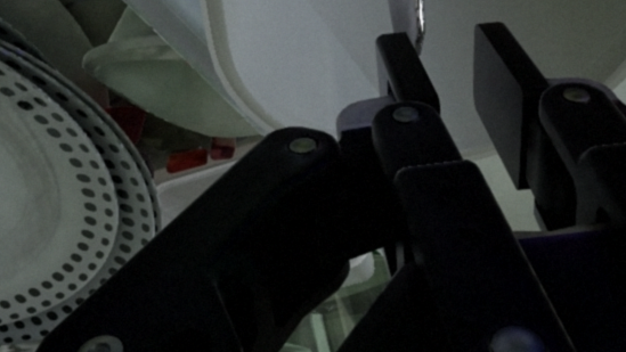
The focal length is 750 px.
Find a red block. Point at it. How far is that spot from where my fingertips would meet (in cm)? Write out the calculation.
Where the fingertips would meet: at (441, 65), depth ≈ 17.4 cm
Red block: at (189, 158), depth ≈ 46.9 cm
Ahead = object depth - fingertip depth = 46.9 - 17.4 = 29.5 cm
Right of the fingertips ≈ -11.7 cm
Down from the fingertips ≈ 5.7 cm
Straight-line distance = √(ahead² + right² + down²) = √(29.5² + (-11.7)² + 5.7²) = 32.2 cm
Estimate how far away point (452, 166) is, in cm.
10.4
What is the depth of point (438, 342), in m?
0.085
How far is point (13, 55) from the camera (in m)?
0.325
